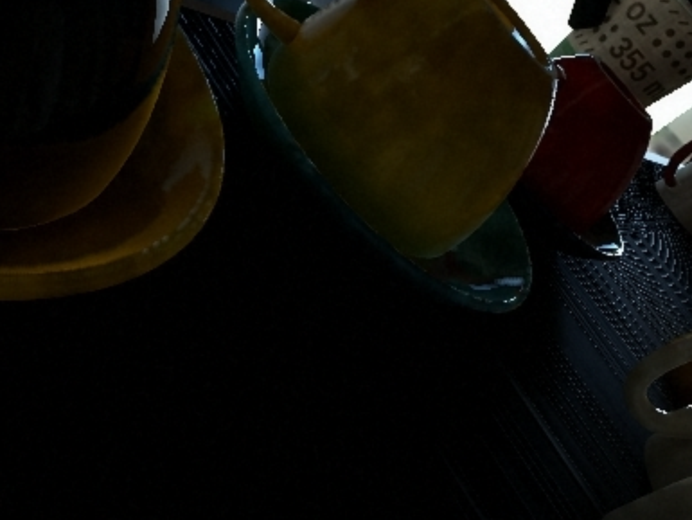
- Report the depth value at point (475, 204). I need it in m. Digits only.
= 0.213
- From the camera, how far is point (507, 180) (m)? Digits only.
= 0.216
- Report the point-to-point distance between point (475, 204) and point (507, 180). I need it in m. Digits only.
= 0.013
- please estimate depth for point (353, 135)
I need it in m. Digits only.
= 0.195
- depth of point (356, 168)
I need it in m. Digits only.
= 0.198
